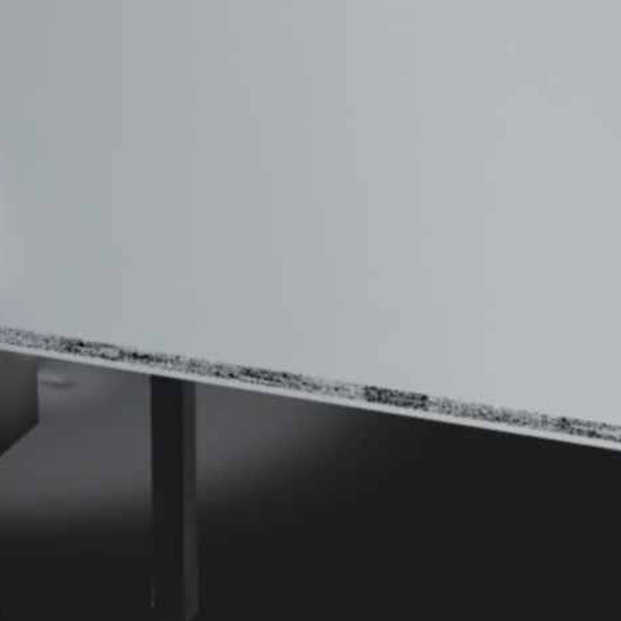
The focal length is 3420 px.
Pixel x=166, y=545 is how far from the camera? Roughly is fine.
~16 feet
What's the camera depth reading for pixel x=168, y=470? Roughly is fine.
~16 feet
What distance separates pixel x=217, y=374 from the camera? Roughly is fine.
~13 feet
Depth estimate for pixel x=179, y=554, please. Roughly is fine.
~16 feet
